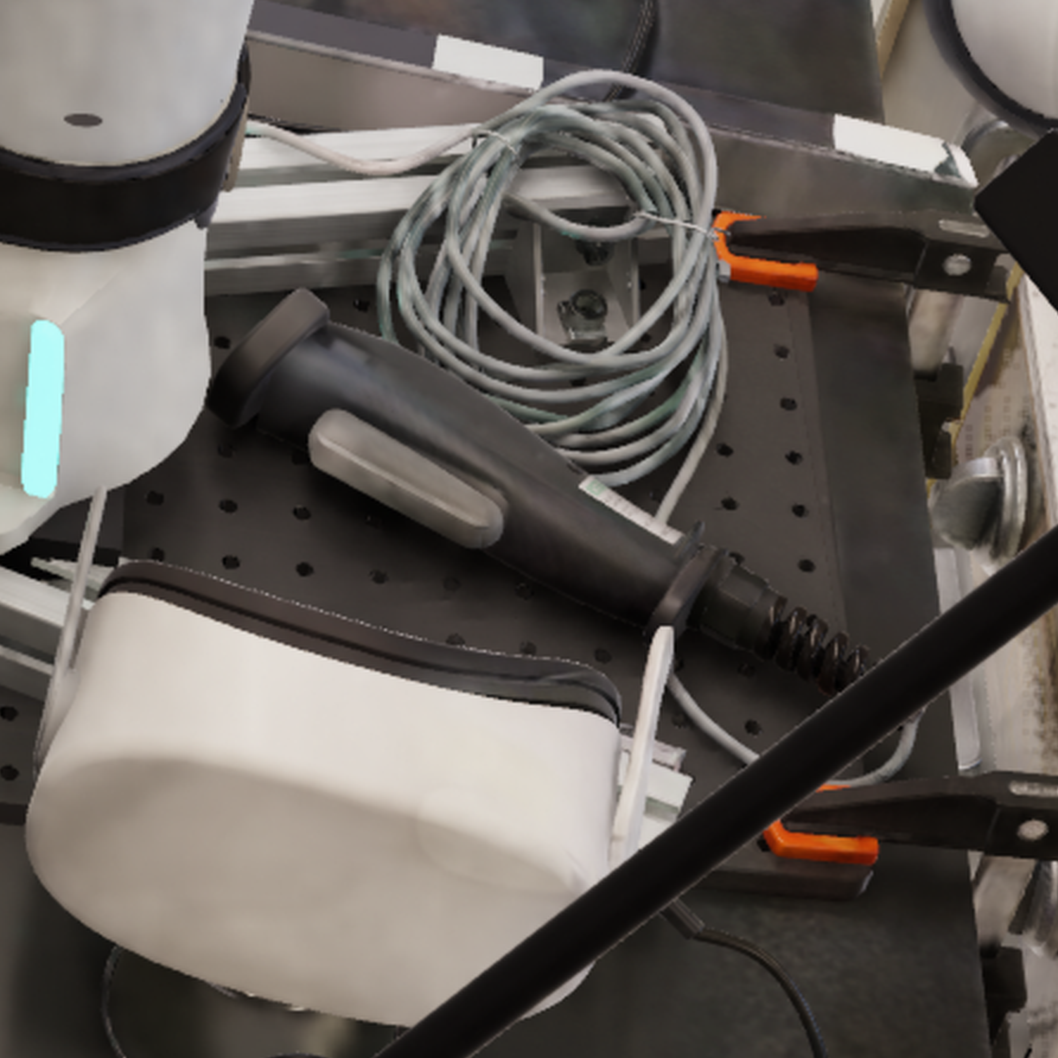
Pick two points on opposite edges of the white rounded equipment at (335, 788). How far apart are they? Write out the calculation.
Real size: about 12.0 cm
Edges: (282, 1003), (376, 626)
Apparent size = sqrt((376 - 282)^2 + (1003 - 626)^2) = 389 px
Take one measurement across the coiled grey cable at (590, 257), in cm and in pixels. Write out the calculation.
Real size: about 11.2 cm
Edges: (450, 164), (720, 343)
Apparent size = sqrt((720 - 450)^2 + (343 - 164)^2) = 324 px
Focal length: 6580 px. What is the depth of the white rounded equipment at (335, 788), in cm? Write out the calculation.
Distance from the camera = focal length * real size / apparent size = 6580 * 12.0 / 389 = 203.0 cm
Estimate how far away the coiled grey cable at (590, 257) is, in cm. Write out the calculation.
Distance from the camera = focal length * real size / apparent size = 6580 * 11.2 / 324 = 227.5 cm
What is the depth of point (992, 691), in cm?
257.9
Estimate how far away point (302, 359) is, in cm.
220.3
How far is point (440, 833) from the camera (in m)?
1.94
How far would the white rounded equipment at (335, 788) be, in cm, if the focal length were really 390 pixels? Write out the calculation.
Distance from the camera = focal length * real size / apparent size = 390 * 12.0 / 389 = 12.0 cm
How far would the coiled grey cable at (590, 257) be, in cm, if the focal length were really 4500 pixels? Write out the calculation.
Distance from the camera = focal length * real size / apparent size = 4500 * 11.2 / 324 = 155.6 cm
